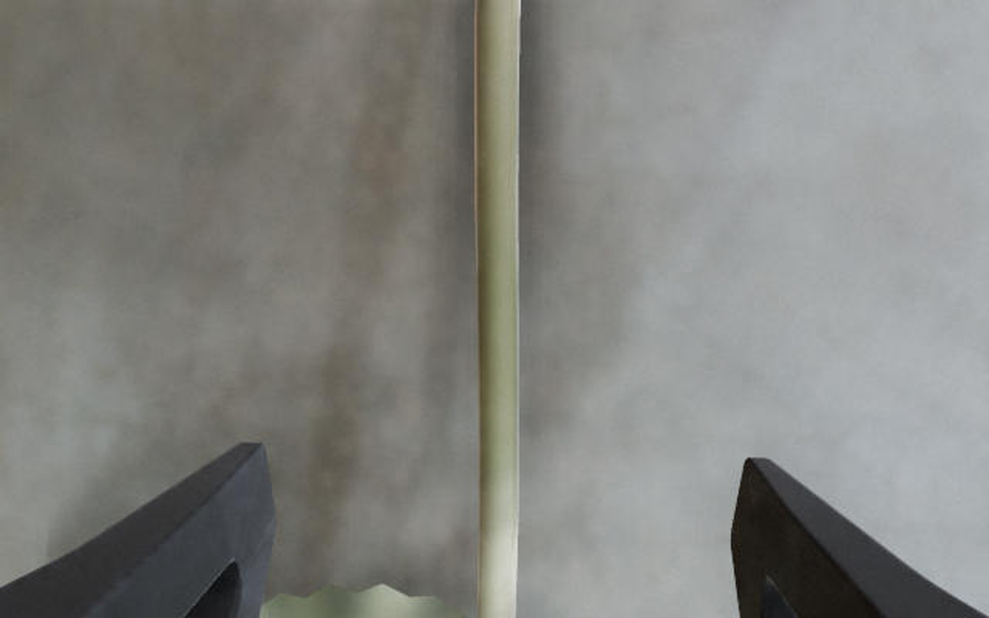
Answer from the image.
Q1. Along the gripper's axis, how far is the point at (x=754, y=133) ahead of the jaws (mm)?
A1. 34mm.

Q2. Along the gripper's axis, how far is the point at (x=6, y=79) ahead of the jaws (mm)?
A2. 35mm.

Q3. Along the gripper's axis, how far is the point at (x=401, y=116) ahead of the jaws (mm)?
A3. 35mm.

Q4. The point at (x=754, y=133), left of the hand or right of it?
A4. Right!

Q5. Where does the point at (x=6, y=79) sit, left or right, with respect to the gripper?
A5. Should be left.

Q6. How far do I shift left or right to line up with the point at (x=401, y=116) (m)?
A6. My estimate is 0.015m left.

